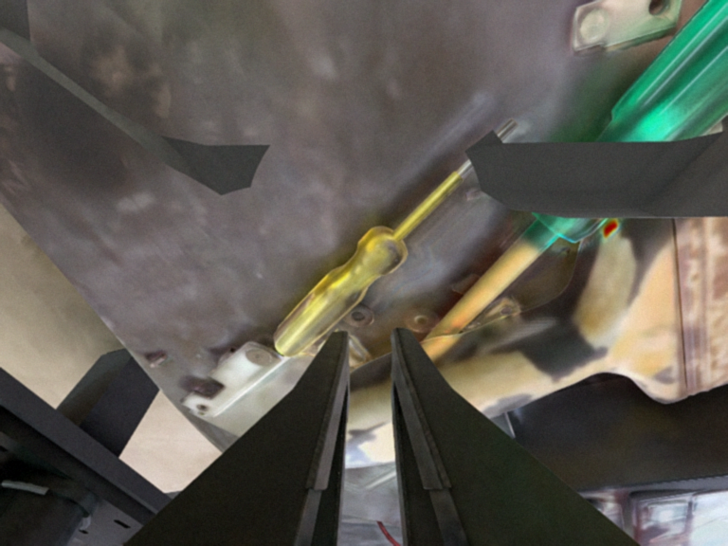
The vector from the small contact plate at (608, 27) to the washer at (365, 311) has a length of 12.0 cm.
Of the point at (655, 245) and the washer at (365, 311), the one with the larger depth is the washer at (365, 311).
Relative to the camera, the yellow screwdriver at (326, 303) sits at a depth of 13.4 cm.
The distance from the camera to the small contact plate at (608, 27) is 9.5 cm.
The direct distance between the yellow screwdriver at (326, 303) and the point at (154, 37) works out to 9.7 cm.
